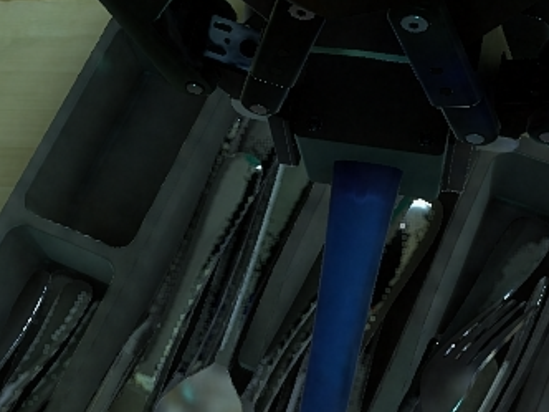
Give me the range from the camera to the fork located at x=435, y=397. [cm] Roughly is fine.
~37 cm.
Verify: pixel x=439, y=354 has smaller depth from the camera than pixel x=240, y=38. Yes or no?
No.
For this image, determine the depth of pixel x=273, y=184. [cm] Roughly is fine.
~43 cm.
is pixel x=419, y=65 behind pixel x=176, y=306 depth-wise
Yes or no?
No.
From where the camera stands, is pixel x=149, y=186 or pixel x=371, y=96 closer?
Pixel x=371, y=96.
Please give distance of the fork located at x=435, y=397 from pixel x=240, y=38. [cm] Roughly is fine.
~19 cm.
